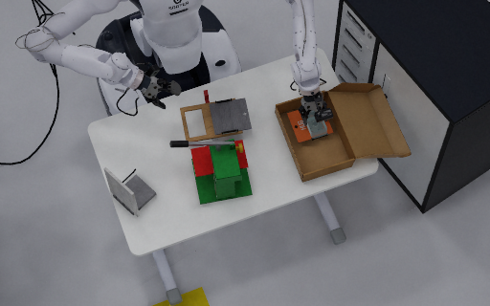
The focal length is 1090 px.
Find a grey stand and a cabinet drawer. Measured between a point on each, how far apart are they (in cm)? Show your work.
Grey stand: at (133, 202), depth ≈ 393.2 cm
Cabinet drawer: at (361, 47), depth ≈ 437.2 cm
Difference across the image ≈ 106.1 cm
Depth difference = 437.2 − 393.2 = 44.0 cm
Total distance = √(difference across the image² + depth difference²) = √(106.1² + 44.0²) = 114.9 cm
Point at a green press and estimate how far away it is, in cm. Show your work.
Pixel: (212, 176)
Edge pixels: (189, 106), (237, 197)
Apparent span = √((237 − 189)² + (197 − 106)²) = 103 px
Real span ≈ 40.5 cm
Depth = focal length × real span ÷ apparent span = 1090 × 40.5 ÷ 103 = 428.6 cm
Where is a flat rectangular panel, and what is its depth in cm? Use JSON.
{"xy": [222, 120], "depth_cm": 415.0}
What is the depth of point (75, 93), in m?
5.09
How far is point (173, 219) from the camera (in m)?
4.06
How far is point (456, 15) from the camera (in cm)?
421.3
